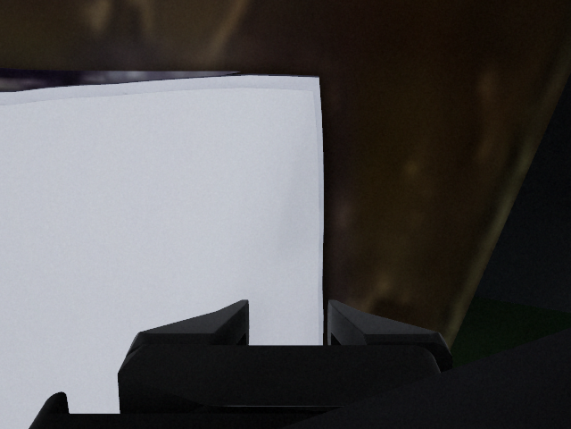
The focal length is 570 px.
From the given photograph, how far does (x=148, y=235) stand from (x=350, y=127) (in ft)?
0.309

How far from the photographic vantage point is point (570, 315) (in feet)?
3.974

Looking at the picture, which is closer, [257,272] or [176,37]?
[176,37]

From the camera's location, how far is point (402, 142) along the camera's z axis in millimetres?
231

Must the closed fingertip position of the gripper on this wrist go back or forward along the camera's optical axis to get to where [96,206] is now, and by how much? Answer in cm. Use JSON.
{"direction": "forward", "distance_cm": 2.3}

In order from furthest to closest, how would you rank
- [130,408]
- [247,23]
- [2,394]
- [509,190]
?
1. [2,394]
2. [509,190]
3. [247,23]
4. [130,408]

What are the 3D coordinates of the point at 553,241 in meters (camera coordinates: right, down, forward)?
(0.418, 0.042, 0.889)

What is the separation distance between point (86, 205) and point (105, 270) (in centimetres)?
3.0

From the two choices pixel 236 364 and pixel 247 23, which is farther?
pixel 247 23

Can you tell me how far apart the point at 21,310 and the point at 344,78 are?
6.72 inches

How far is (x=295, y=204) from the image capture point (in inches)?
9.12

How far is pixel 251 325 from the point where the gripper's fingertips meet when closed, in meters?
0.045

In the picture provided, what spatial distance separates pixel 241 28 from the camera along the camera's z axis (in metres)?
0.217

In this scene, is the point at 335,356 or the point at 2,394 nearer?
the point at 335,356

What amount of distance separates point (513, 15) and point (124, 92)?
0.492ft

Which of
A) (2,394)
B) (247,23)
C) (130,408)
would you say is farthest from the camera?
(2,394)

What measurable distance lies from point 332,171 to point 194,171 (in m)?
0.056

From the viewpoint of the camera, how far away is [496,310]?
1211mm

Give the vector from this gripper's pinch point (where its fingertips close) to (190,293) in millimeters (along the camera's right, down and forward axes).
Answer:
(-42, -4, 36)

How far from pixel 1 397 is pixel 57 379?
3.0 cm

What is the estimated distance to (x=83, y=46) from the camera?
22.0cm

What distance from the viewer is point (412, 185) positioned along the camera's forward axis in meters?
0.237

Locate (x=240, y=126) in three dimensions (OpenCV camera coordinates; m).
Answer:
(-0.017, -0.034, 0.221)

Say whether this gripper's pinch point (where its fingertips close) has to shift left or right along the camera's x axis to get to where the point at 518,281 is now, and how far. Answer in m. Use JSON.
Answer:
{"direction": "right", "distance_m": 0.373}

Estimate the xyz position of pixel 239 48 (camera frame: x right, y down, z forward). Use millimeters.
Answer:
(-18, -64, 219)

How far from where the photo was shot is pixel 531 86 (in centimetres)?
22.2

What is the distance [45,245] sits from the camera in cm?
24.0
